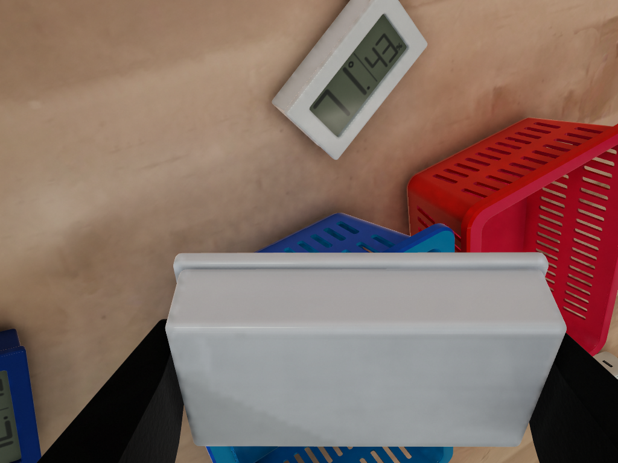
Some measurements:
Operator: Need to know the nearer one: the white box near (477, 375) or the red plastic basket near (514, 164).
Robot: the white box
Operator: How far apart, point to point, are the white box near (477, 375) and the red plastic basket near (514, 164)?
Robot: 192 mm
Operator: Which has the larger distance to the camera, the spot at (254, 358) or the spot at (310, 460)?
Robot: the spot at (310, 460)
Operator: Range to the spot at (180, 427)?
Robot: 94 mm
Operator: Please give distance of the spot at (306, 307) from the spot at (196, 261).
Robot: 19 mm
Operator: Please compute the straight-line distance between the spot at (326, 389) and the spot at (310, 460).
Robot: 239 mm
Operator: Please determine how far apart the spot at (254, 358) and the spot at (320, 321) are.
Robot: 11 mm
